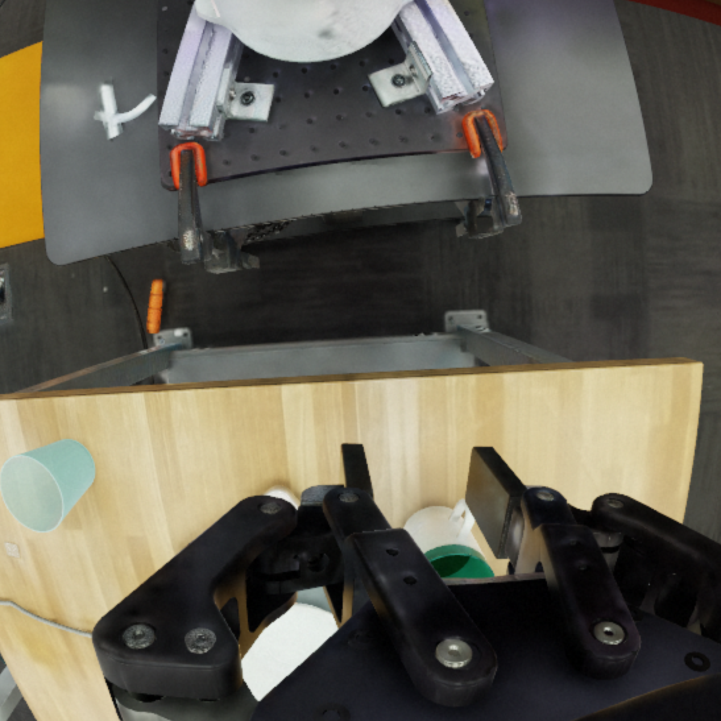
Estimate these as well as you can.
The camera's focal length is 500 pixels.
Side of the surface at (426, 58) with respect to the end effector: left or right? Right, that's it.
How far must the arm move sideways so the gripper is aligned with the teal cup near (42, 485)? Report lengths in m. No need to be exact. 0.33 m to the left, roughly.
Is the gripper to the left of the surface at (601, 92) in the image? yes
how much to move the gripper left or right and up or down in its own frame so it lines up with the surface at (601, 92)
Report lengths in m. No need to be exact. Move 0.23 m to the right and 0.24 m up.
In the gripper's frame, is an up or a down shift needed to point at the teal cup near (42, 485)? The gripper should go down.
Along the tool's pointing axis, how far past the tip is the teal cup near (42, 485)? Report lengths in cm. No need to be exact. Roughly 26 cm ahead of the tips.
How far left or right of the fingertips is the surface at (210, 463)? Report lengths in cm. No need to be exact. Something like 14 cm to the left.
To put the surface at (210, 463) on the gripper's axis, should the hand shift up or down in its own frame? Move down.
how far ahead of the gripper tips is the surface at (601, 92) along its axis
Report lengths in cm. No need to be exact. Estimated 28 cm.
